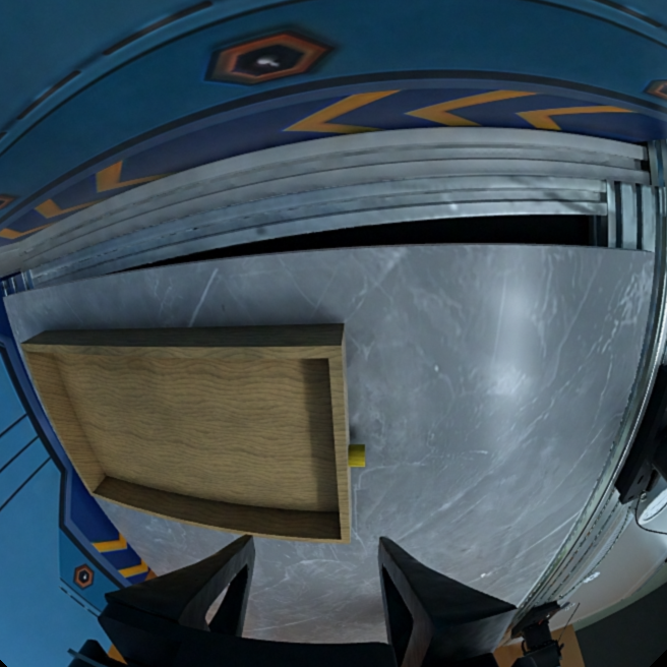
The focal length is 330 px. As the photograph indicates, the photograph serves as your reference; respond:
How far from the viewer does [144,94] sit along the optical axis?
3.22 inches

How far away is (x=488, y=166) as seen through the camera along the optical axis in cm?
20.8

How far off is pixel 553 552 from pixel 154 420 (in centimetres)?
56.4

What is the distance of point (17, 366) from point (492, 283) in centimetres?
54.1

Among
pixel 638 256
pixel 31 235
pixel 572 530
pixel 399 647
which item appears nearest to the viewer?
pixel 399 647

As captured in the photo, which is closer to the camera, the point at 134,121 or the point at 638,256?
the point at 134,121

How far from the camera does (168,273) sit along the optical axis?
8.76 inches

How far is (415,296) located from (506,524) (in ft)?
1.003

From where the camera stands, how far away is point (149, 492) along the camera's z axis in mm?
308

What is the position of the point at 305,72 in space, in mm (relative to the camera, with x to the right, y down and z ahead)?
(-11, -103, 99)

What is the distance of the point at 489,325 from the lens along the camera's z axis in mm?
219

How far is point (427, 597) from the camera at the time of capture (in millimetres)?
64

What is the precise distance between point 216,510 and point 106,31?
37.0 cm

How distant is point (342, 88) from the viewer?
0.403 feet

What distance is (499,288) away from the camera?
0.208 m

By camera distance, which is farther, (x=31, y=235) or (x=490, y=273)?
(x=31, y=235)

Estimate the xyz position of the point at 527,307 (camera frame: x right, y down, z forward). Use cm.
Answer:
(14.3, -1.8, 21.2)
